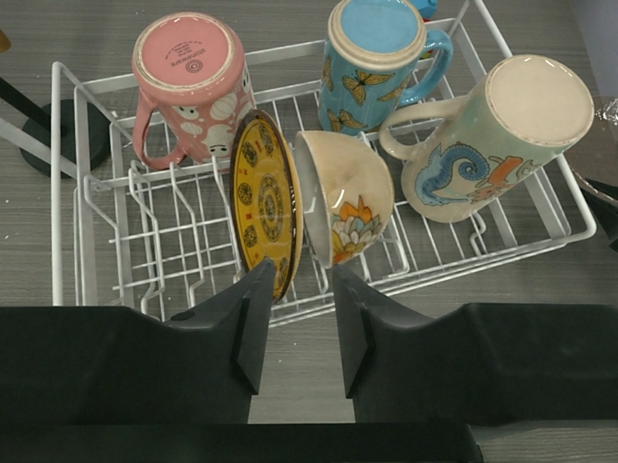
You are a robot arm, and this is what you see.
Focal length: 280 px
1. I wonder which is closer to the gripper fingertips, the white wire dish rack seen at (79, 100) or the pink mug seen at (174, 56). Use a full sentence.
When the white wire dish rack seen at (79, 100) and the pink mug seen at (174, 56) are compared by distance to the fingertips, the closer is the pink mug.
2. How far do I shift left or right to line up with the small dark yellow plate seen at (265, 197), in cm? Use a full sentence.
To line the gripper up with the small dark yellow plate seen at (265, 197), it needs to move 3.4 centimetres to the left.
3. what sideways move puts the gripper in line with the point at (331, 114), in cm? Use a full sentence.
Measured left/right from the fingertips, the point at (331, 114) sits 2.8 centimetres to the right.
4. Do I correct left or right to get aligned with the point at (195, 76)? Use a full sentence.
With the gripper as reference, the point at (195, 76) sits to the left.
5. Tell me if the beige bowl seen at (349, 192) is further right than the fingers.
yes
